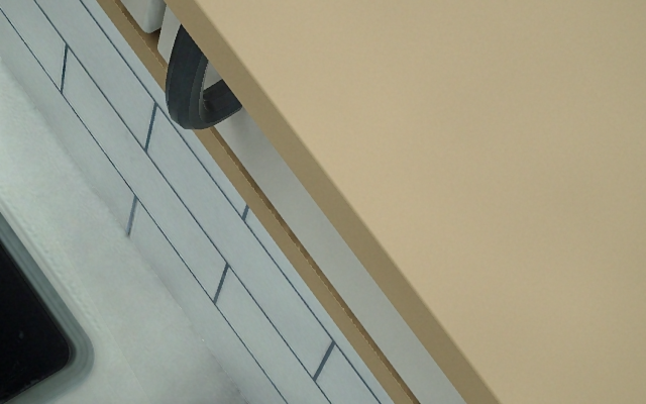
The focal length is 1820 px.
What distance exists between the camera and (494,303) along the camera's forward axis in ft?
0.765

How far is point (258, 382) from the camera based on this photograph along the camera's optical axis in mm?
656

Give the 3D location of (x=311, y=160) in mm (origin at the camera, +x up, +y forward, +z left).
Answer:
(5, 238, 2)

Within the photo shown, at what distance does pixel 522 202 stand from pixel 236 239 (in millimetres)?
365

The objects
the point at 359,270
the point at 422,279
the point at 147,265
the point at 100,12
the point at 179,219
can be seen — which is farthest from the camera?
the point at 147,265

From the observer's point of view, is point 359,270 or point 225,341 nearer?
point 359,270

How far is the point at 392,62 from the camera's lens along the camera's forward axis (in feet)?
0.804

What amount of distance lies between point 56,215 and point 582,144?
18.47 inches

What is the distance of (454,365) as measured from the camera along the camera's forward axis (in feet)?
0.765

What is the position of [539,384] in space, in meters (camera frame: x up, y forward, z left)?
(-0.023, 0.230, -0.027)

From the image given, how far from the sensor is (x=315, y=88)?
24.1 centimetres

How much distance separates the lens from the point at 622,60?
0.827ft

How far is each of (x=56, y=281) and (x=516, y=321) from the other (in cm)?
46.8

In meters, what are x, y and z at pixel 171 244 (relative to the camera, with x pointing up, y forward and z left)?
(-0.016, 0.659, 0.055)

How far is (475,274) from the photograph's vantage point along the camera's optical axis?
23.4 centimetres

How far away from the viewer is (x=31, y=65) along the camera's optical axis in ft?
2.261

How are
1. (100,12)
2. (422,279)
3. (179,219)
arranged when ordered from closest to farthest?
(422,279) → (100,12) → (179,219)

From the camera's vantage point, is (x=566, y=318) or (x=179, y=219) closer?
(x=566, y=318)

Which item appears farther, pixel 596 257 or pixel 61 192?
pixel 61 192

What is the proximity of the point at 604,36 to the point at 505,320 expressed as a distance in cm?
4.6

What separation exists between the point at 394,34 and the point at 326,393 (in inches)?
14.46

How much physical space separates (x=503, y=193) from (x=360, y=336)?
145 mm

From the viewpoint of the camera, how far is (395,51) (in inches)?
9.68
